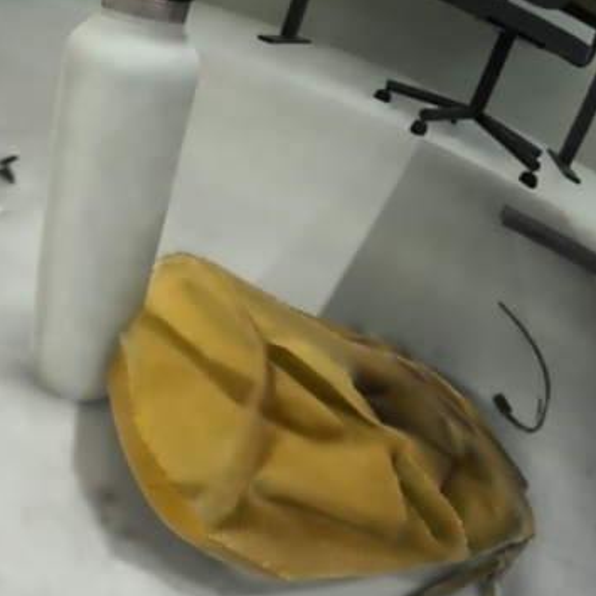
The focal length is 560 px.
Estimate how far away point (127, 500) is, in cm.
31.0
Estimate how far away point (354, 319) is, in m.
0.554
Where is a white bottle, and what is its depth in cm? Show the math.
Pixel: (110, 243)
Edges: (50, 156), (173, 185)
Apparent size = √((173 - 50)² + (185 - 156)²) = 126 px
Real size ≈ 6.9 cm
Distance from the camera = focal length × real size / apparent size = 560 × 6.9 / 126 = 30.7 cm
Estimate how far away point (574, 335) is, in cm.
69.6
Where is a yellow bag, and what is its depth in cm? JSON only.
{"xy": [364, 460], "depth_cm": 29.0}
